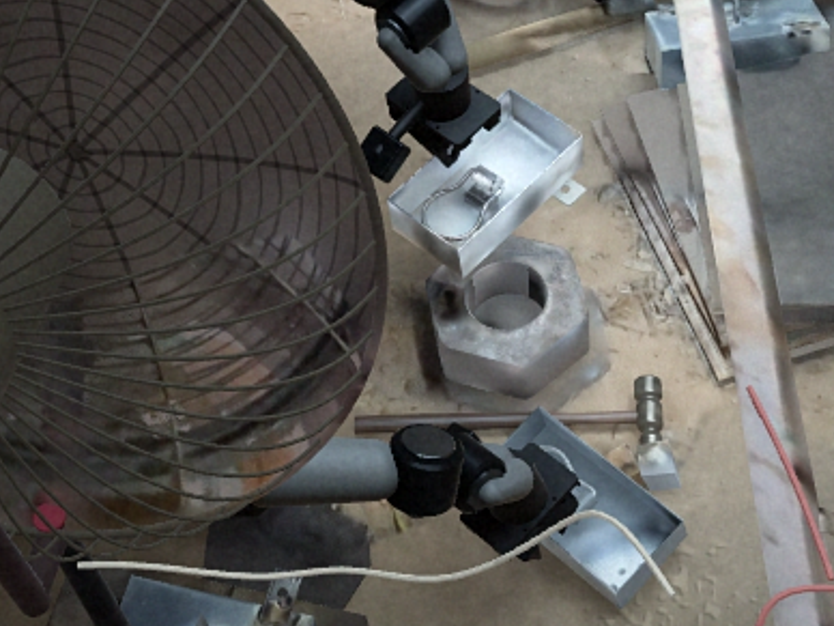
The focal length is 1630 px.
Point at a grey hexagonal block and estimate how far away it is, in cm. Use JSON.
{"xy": [538, 315], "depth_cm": 176.3}
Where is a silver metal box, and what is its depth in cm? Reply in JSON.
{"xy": [443, 196], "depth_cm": 170.1}
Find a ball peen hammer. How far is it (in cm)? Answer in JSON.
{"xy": [648, 407], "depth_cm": 165.9}
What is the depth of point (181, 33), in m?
0.892
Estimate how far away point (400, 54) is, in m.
1.530
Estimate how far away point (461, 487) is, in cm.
140.6
